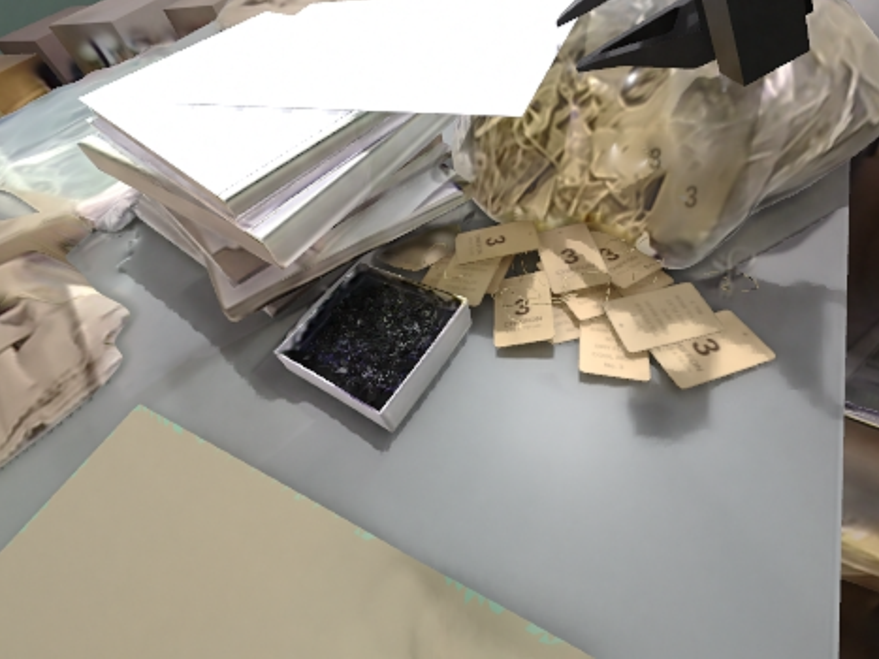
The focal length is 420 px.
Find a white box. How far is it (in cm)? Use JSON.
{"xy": [433, 360], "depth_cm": 27.9}
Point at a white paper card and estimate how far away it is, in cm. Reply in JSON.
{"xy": [416, 49], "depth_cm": 31.2}
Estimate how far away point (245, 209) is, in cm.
24.5
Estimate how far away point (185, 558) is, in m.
0.234
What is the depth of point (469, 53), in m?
0.291
